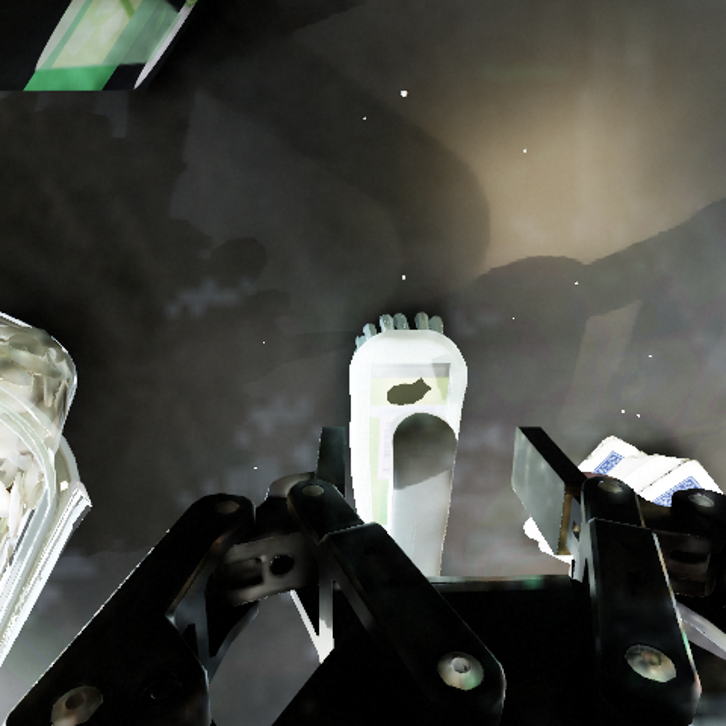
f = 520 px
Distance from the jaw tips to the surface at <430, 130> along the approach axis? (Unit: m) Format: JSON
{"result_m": 0.028}
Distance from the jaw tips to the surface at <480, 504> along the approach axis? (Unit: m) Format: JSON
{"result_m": 0.059}
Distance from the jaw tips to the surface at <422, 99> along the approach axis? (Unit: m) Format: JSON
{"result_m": 0.026}
